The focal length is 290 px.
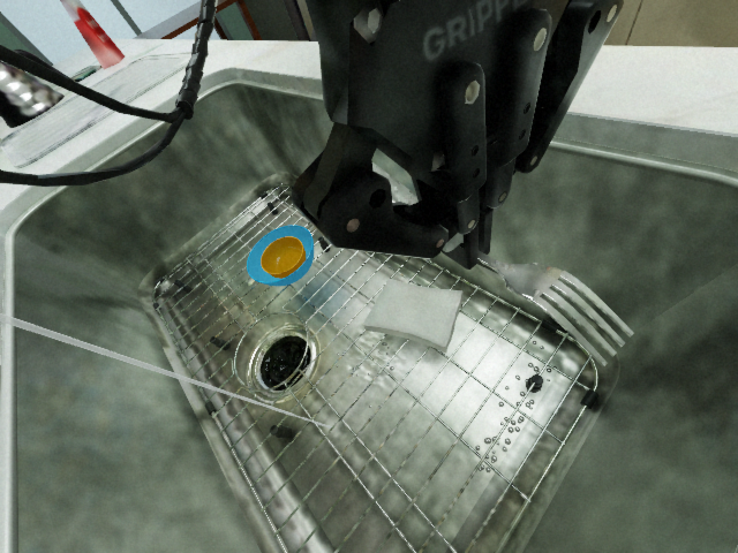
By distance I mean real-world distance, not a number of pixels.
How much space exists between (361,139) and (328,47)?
2.1 cm

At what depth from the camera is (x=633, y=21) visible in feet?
3.255

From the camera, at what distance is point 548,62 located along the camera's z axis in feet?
0.382

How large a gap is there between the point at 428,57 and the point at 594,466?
0.283 meters

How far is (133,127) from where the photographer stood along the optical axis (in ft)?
1.546

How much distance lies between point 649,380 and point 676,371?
0.097 ft

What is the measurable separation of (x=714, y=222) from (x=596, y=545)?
197 millimetres

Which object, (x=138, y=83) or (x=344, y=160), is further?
(x=138, y=83)

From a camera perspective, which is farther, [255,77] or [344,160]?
[255,77]

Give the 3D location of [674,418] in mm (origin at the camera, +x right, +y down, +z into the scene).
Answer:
(174, 81, 163)

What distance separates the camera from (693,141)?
157 millimetres

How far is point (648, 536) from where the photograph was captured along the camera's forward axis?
0.422 ft

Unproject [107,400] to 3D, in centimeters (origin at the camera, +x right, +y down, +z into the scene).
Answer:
(-26.2, 12.4, 28.7)

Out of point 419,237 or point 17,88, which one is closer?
point 419,237

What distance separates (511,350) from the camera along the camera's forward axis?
34.8 centimetres

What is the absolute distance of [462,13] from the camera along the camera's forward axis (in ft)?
0.218

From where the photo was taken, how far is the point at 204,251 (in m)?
0.623

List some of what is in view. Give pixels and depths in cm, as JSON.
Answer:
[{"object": "red packet", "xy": [76, 7], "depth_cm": 76.5}, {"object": "fork", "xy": [543, 279], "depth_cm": 13.0}, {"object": "sink rack", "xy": [585, 402], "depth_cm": 27.7}, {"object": "white sponge", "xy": [407, 308], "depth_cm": 36.3}, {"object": "blue bowl", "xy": [276, 234], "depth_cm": 49.5}]
